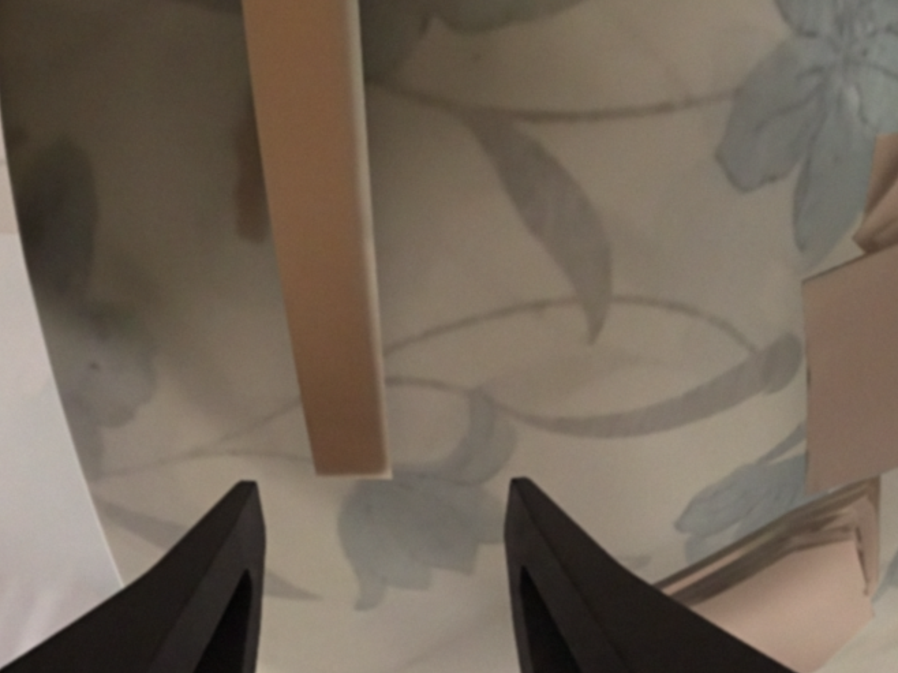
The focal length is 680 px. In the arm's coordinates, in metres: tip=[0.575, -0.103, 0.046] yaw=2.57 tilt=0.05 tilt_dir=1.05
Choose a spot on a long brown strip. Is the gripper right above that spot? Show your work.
Long brown strip: pixel (311, 228)
Going straight down, the gripper lands at: (381, 279)
Offset right in the image ≈ -0.017 m
Offset up in the image ≈ 0.017 m
Image right, in the arm's axes = (cos(yaw), sin(yaw)) = (cos(2.57), sin(2.57)) = (-0.841, 0.541)
Image up, in the arm's axes = (-sin(yaw), cos(yaw)) = (-0.541, -0.841)
Move = offset right × image right + offset up × image up = -0.017 × (-0.841, 0.541) + 0.017 × (-0.541, -0.841) = (0.005, -0.023) m
Goal = tip + move = (0.575, -0.103) + (0.005, -0.023) = (0.580, -0.126) m
Distance to move = √(0.005² + (-0.023)²) = 0.024 m
Lined up (within 0.02 m)? 0.024 ≥ 0.02, so no
